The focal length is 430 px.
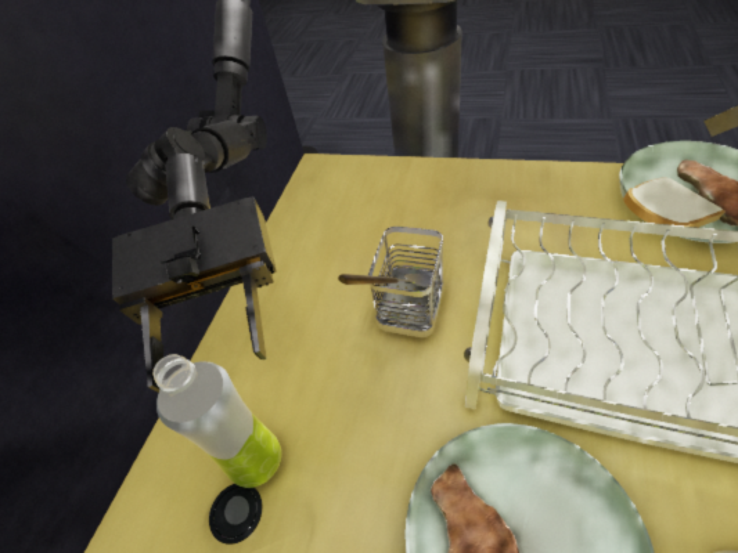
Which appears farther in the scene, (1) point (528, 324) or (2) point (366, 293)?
(2) point (366, 293)

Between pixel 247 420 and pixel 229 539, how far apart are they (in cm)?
14.3

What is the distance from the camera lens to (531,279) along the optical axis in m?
0.585

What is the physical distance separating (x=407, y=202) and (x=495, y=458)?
1.416 feet

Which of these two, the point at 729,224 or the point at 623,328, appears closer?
the point at 623,328

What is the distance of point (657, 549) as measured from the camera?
38.9 cm

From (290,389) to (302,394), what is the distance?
19 mm

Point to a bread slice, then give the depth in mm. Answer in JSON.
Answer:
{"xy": [658, 205], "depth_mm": 598}

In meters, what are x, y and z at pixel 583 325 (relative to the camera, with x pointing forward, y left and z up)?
(0.532, -0.266, -0.061)

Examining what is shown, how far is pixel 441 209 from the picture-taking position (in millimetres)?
710

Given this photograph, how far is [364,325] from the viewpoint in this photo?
1.918ft

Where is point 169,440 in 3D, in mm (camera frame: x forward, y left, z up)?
(517, 245, -201)

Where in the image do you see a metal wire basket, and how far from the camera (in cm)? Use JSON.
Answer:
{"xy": [414, 302], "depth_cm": 58.6}

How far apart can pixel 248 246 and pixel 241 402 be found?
0.529 feet

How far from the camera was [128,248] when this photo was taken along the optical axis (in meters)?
0.466

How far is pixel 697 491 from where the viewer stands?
41.3 cm

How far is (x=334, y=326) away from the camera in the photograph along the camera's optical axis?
23.23 inches

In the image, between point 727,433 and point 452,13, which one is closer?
point 727,433

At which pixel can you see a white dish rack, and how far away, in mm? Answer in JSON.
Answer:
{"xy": [482, 333], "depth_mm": 424}

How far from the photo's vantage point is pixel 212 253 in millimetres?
453
